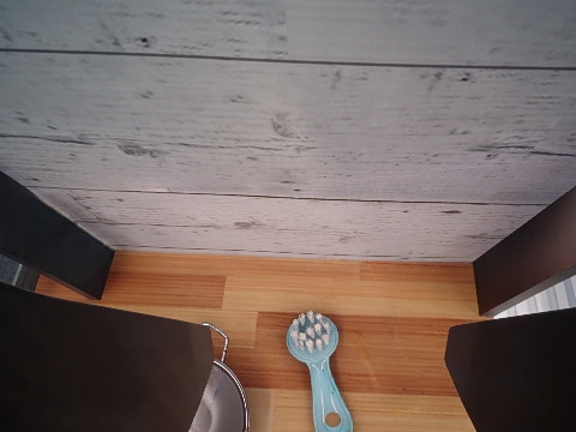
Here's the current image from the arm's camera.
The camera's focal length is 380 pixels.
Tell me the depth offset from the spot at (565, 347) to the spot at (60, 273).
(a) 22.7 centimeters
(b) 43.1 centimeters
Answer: a
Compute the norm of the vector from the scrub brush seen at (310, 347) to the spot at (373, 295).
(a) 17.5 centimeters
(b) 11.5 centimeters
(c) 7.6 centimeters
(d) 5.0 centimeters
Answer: c
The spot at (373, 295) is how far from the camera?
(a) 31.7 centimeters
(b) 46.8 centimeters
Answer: a
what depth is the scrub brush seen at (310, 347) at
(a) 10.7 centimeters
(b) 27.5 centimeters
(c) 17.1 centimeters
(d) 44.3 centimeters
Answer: b
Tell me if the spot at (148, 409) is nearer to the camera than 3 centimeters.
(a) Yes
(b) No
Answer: b
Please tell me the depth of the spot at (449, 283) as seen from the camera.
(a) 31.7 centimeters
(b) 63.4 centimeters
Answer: a
